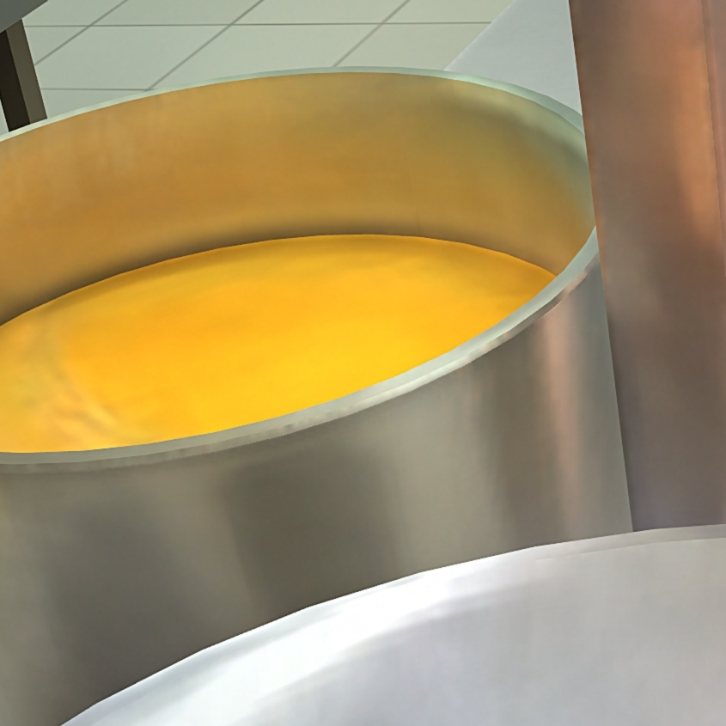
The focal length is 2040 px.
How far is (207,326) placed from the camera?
517mm

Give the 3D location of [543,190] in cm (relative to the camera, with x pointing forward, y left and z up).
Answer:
(49.9, -4.4, 4.2)

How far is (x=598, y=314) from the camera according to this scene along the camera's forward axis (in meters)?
0.423

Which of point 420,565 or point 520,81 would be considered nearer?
point 420,565

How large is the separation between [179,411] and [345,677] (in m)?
0.156

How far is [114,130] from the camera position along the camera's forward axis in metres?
0.536

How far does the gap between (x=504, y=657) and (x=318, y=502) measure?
2.38 inches

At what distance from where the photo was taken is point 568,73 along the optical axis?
0.865 m

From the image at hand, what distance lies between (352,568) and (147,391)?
0.115 m

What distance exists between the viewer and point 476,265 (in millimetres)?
520

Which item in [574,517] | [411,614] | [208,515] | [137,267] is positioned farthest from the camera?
[137,267]

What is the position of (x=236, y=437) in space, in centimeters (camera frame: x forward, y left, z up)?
(37.0, 2.3, -1.4)

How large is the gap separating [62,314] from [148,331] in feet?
0.098

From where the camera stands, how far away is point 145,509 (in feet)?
1.247

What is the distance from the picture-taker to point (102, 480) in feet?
1.238

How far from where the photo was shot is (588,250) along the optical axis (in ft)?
1.352

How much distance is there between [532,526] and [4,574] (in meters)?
0.106

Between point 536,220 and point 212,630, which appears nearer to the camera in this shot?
point 212,630

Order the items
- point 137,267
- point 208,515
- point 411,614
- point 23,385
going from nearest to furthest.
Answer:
point 411,614 < point 208,515 < point 23,385 < point 137,267

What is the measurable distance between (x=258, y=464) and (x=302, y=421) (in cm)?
1.3

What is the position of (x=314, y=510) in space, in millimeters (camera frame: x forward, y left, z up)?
(385, 9, -28)

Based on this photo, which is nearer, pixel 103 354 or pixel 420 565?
pixel 420 565

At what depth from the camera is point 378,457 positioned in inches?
15.14
